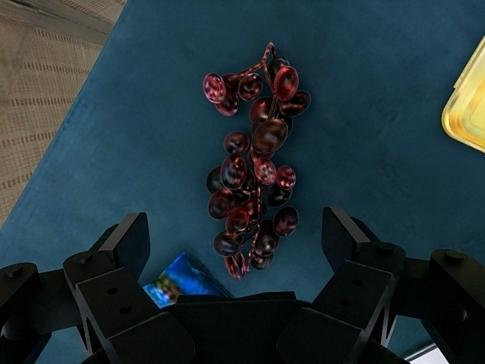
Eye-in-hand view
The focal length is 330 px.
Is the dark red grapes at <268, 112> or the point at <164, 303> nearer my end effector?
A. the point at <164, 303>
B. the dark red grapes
B

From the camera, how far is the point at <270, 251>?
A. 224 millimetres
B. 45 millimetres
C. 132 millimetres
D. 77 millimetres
A

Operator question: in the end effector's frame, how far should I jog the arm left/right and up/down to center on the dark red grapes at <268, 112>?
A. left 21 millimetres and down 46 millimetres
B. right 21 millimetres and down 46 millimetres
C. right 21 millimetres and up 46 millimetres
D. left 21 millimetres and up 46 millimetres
C

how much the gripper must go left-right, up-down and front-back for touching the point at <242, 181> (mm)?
right 4 millimetres, up 7 millimetres and forward 49 millimetres

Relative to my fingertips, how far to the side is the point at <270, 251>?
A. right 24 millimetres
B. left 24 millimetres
A

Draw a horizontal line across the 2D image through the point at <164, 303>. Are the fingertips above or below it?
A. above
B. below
A

